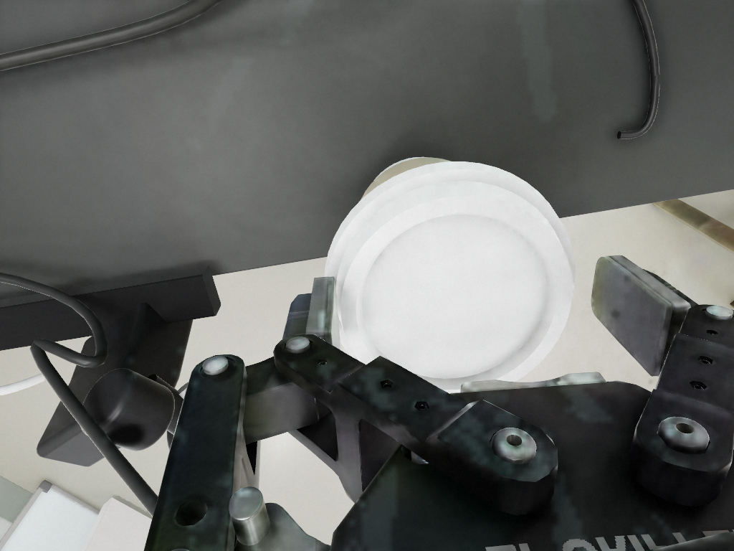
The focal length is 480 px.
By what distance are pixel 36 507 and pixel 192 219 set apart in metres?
1.482

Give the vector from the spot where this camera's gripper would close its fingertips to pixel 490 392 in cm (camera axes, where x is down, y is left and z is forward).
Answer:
(2.4, 0.7, -7.5)

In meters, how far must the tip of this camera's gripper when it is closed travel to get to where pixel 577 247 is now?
1.084

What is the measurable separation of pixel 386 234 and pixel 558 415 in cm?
7.5

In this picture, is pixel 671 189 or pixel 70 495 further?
pixel 70 495

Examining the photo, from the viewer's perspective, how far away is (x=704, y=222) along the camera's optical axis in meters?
0.971

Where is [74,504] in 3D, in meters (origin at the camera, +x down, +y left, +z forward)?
(0.658, 0.841, 1.384)

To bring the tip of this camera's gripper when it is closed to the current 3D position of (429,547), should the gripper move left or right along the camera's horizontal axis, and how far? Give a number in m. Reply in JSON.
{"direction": "left", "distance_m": 0.023}

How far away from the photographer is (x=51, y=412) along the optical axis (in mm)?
1267

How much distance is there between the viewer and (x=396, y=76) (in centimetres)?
22.6

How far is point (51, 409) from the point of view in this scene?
1263 millimetres

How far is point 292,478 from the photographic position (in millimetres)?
1414

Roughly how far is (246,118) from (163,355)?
0.122 m

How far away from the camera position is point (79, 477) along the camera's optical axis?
1.367 meters

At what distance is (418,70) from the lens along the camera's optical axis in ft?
0.739

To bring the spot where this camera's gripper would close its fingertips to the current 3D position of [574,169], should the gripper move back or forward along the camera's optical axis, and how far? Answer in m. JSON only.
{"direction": "forward", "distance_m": 0.074}

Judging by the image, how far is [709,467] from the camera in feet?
0.221

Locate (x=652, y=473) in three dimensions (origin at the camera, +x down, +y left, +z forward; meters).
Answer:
(0.029, -0.042, 0.071)

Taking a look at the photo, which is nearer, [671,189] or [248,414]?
[248,414]

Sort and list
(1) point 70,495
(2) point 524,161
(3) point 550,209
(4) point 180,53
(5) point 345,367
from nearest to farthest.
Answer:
(5) point 345,367, (3) point 550,209, (4) point 180,53, (2) point 524,161, (1) point 70,495

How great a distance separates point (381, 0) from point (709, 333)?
18.4cm

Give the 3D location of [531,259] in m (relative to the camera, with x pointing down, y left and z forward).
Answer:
(-0.005, -0.054, 0.157)

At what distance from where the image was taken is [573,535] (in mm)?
68

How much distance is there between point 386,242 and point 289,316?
0.123 feet

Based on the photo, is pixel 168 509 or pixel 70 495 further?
pixel 70 495

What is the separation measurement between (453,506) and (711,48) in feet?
0.831

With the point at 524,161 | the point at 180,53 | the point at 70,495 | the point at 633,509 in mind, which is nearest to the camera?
the point at 633,509
